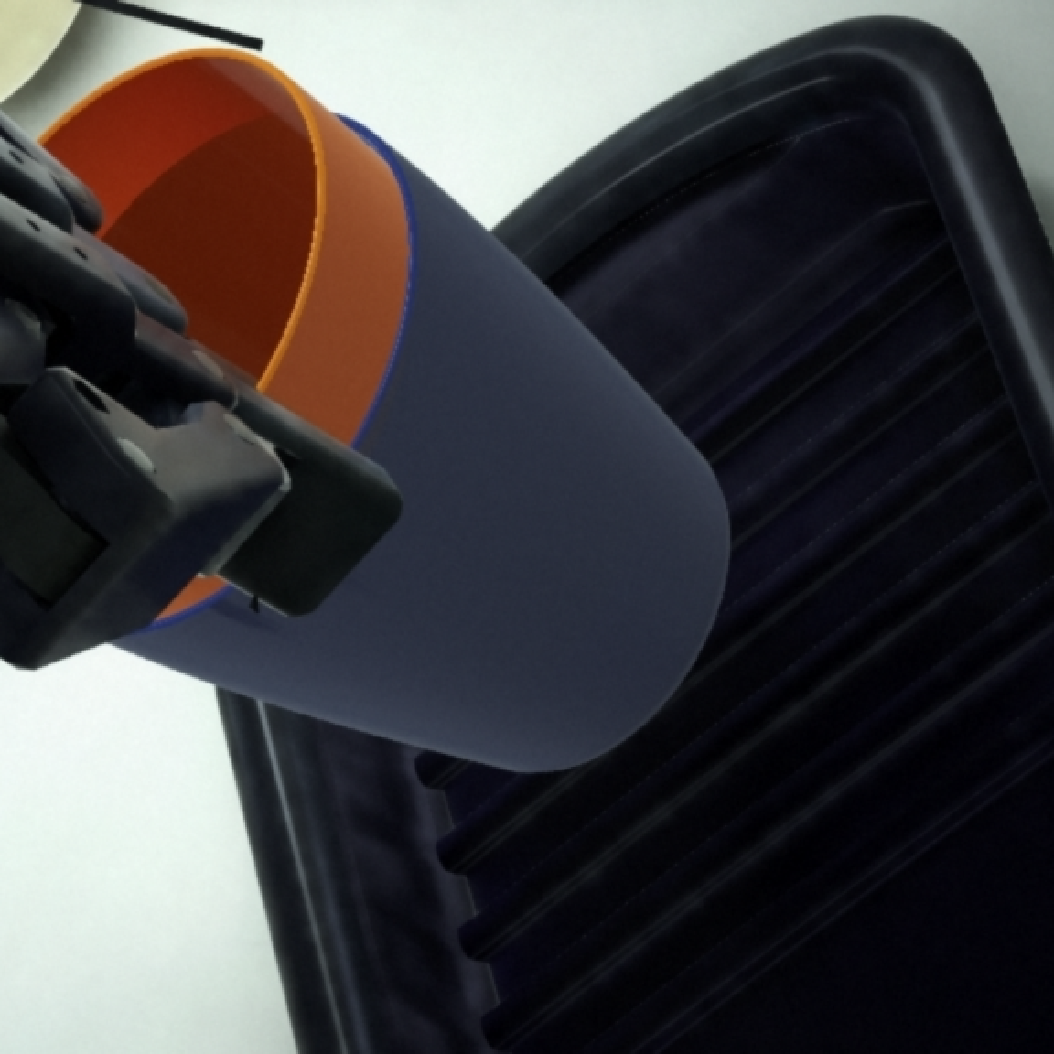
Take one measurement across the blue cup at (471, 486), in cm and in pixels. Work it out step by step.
Physical size ≈ 6.4 cm
Endpoints: (367, 732), (553, 294)
Apparent size = √((553 - 367)² + (732 - 294)²) = 476 px
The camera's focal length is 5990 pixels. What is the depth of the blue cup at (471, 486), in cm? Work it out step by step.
Depth = focal length × physical size / apparent size = 5990 × 6.4 / 476 = 80.5 cm
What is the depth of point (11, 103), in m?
1.07
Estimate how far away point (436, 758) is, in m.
0.90
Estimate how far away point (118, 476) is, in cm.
66.9
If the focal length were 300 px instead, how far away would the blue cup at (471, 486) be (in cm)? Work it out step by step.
Depth = focal length × physical size / apparent size = 300 × 6.4 / 476 = 4.0 cm
